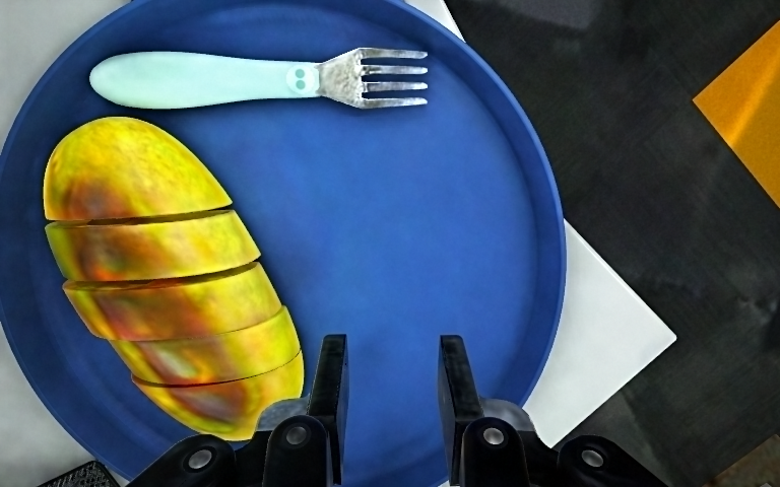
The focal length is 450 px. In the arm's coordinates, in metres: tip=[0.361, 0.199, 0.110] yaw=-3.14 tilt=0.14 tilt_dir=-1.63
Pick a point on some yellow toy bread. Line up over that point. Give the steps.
Yellow toy bread: at (190, 293)
Going straight down, the gripper lands at: (390, 286)
Offset right in the picture ≈ -0.078 m
Offset up in the picture ≈ 0.008 m
Picture right, in the arm's axes = (cos(yaw), sin(yaw)) = (cos(-3.14), sin(-3.14)) = (-1.000, -0.002)
Picture up, in the arm's axes = (-sin(yaw), cos(yaw)) = (0.002, -1.000)
Move = offset right × picture right + offset up × picture up = -0.078 × (-1.000, -0.002) + 0.008 × (0.002, -1.000) = (0.078, -0.008) m
Target = tip + move = (0.361, 0.199) + (0.078, -0.008) = (0.439, 0.191) m
Distance to move = √(0.078² + (-0.008)²) = 0.078 m
Lined up before the move (within 0.02 m)? 0.078 ≥ 0.02, so no
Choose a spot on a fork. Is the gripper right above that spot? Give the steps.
Fork: at (146, 70)
Going straight down, the gripper lands at: (390, 286)
Offset right in the picture ≈ -0.097 m
Offset up in the picture ≈ 0.093 m
Picture right, in the arm's axes = (cos(yaw), sin(yaw)) = (cos(-3.14), sin(-3.14)) = (-1.000, -0.002)
Picture up, in the arm's axes = (-sin(yaw), cos(yaw)) = (0.002, -1.000)
Move = offset right × picture right + offset up × picture up = -0.097 × (-1.000, -0.002) + 0.093 × (0.002, -1.000) = (0.097, -0.093) m
Target = tip + move = (0.361, 0.199) + (0.097, -0.093) = (0.458, 0.106) m
Distance to move = √(0.097² + (-0.093)²) = 0.134 m
Lined up (within 0.02 m)? 0.134 ≥ 0.02, so no
